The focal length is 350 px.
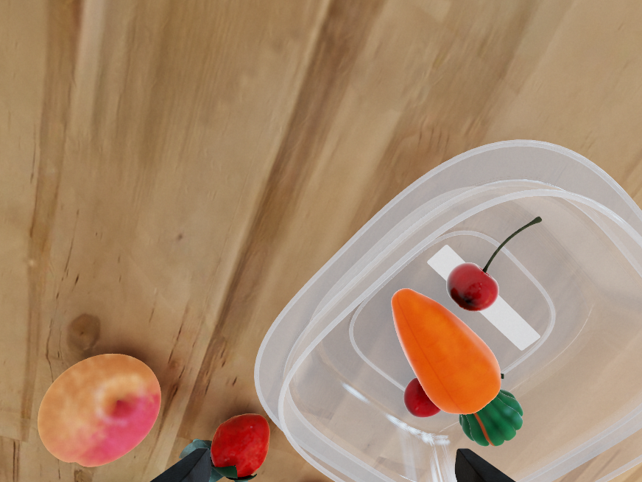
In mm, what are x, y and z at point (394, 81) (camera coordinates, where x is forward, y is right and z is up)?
(151, 32, 68)

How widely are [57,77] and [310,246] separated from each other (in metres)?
0.13

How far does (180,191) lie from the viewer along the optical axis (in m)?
0.17

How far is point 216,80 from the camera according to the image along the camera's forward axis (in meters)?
0.15

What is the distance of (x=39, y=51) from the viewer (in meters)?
0.15

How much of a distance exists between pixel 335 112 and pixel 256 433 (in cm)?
17.8

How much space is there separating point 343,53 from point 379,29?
1.7cm

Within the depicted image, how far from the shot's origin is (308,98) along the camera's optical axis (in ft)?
0.51

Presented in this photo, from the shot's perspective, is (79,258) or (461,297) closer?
(461,297)

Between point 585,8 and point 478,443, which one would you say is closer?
point 585,8

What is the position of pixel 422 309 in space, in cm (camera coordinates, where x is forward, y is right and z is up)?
(16.1, 4.8, -3.3)

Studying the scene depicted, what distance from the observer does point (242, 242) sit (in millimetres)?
178

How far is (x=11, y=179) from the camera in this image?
16.9 cm

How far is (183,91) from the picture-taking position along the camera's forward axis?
154 mm

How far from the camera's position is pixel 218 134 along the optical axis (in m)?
0.16

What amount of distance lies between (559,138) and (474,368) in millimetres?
112

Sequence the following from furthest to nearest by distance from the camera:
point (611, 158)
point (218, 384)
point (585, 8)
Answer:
point (218, 384) → point (611, 158) → point (585, 8)
